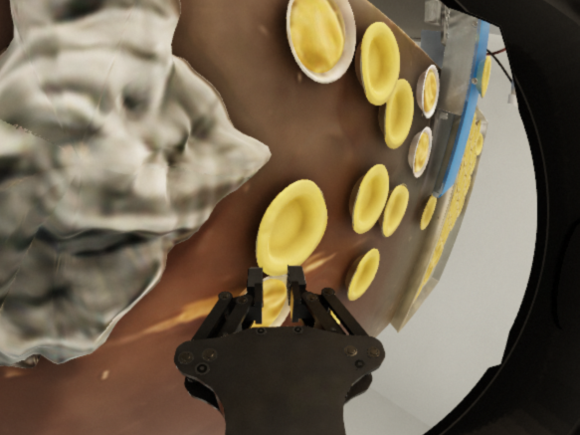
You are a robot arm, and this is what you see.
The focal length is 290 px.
gripper advance to level with the spot at (314,126) ... 3.1 inches.
the filled white cup seen at (313,5) camera range ... 5.9 inches.
lateral correction for the filled tart mold seen at (429,103) ... Right.
gripper advance to level with the filled tart mold seen at (429,103) ... 8.7 inches.
